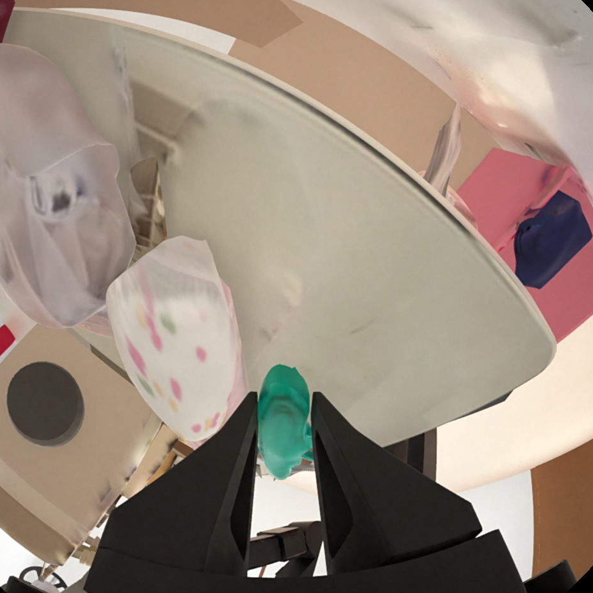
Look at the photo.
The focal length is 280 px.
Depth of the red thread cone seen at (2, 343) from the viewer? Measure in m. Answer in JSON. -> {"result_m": 0.35}
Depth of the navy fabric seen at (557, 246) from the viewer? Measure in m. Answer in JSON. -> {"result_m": 0.30}
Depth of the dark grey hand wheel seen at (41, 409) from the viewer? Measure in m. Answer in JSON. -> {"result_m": 0.12}
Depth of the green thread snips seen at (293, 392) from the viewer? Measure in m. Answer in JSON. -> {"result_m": 0.09}
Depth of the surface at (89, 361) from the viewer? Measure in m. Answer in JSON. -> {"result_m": 0.19}
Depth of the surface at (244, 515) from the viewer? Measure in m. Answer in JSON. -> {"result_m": 0.07}
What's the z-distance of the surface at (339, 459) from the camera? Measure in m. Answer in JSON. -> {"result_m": 0.06}
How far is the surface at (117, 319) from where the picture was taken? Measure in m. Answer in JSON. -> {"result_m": 0.09}
